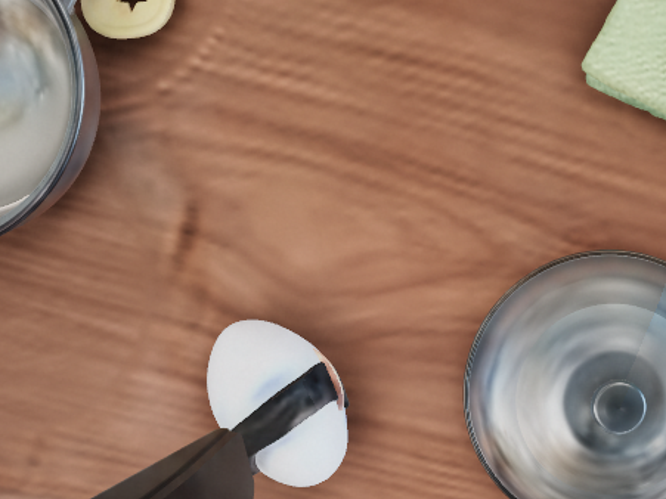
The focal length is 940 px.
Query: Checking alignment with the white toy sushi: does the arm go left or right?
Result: Left
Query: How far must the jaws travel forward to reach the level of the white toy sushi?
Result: ~114 mm
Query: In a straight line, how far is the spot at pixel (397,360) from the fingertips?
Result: ~196 mm
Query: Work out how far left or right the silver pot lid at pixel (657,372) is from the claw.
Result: Right: 53 mm
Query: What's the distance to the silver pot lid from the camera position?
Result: ~288 mm
